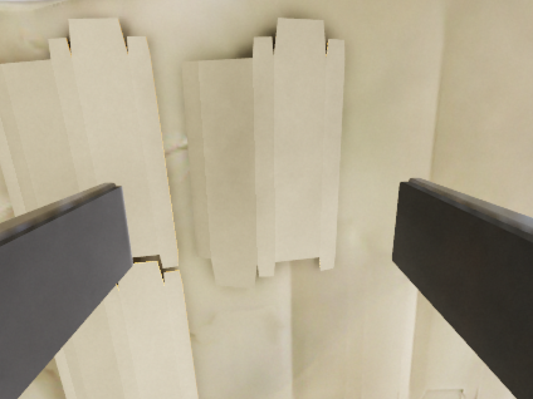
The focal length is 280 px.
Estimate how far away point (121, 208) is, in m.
0.088
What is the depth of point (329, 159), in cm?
15.0
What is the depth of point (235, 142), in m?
0.144
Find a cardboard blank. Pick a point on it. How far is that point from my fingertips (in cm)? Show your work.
Where the fingertips would meet: pixel (263, 225), depth ≈ 9.3 cm
Cardboard blank: pixel (249, 124), depth ≈ 14.0 cm
Ahead = object depth − fingertip depth = 14.0 − 9.3 = 4.7 cm
Right of the fingertips ≈ -0.7 cm
Down from the fingertips ≈ -4.3 cm
Straight-line distance = √(ahead² + right² + down²) = √(4.7² + (-0.7)² + (-4.3)²) = 6.4 cm
